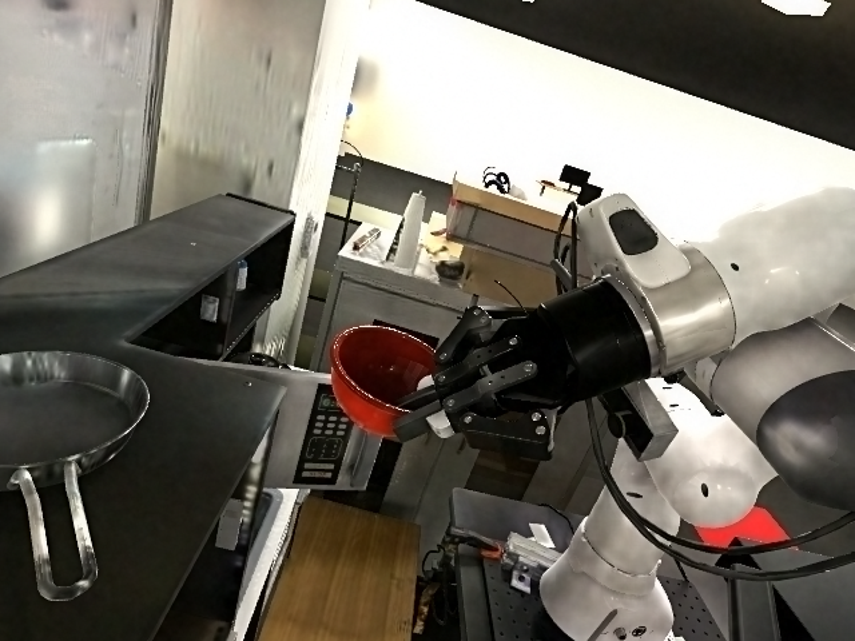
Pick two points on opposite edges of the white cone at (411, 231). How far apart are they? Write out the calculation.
Actual size: about 20.3 cm
Opposite edges: (397, 266), (425, 197)
Size in pixels = sqrt((425 - 397)^2 + (266 - 197)^2) = 74 px
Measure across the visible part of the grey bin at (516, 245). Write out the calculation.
Actual size: about 10.7 cm
Opposite edges: (497, 255), (509, 216)
Size in pixels = sqrt((509 - 497)^2 + (255 - 216)^2) = 41 px
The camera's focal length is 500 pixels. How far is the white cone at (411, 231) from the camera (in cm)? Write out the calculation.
Depth = focal length * actual size / size in pixels = 500 * 20.3 / 74 = 137.2 cm
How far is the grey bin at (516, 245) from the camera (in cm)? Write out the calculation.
Depth = focal length * actual size / size in pixels = 500 * 10.7 / 41 = 130.5 cm
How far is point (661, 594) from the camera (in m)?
0.776
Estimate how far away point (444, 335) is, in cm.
143.1
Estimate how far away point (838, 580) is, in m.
1.045
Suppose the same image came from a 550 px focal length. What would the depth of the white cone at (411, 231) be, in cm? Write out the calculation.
Depth = focal length * actual size / size in pixels = 550 * 20.3 / 74 = 150.9 cm
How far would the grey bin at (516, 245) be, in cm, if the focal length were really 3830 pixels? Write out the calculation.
Depth = focal length * actual size / size in pixels = 3830 * 10.7 / 41 = 999.5 cm
